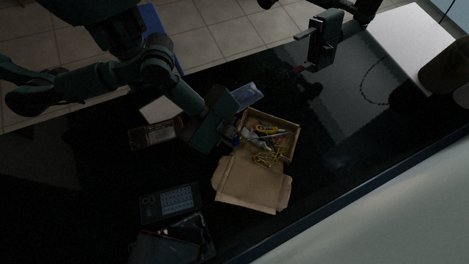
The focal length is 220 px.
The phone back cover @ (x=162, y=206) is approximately 0.08 m in width.
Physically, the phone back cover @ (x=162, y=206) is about 0.16 m in length.
